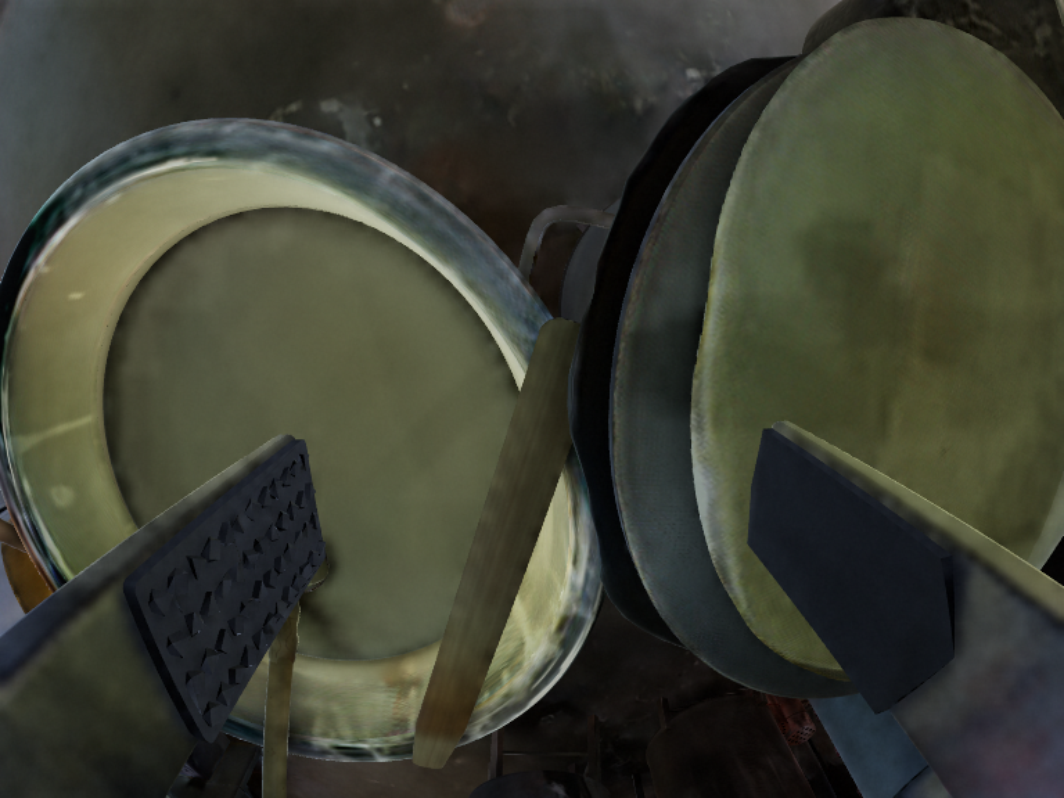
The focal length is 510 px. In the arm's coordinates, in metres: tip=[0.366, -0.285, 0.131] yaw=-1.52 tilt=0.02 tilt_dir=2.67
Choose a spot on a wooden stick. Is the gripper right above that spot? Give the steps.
Wooden stick: pixel (485, 578)
Spot straight below the gripper: (530, 339)
Gap right in the image ≈ -0.033 m
Gap up in the image ≈ -0.158 m
Image right, in the arm's axes = (cos(yaw), sin(yaw)) = (cos(-1.52), sin(-1.52)) = (0.051, -0.999)
Image up, in the arm's axes = (-sin(yaw), cos(yaw)) = (0.999, 0.051)
Move = gap right × image right + gap up × image up = -0.033 × (0.051, -0.999) + (-0.158) × (0.999, 0.051) = (-0.160, 0.025) m
Goal = tip + move = (0.366, -0.285) + (-0.160, 0.025) = (0.206, -0.260) m
Distance to move = √((-0.160)² + 0.025²) = 0.162 m
Lined up (within 0.02 m)? 0.162 ≥ 0.02, so no
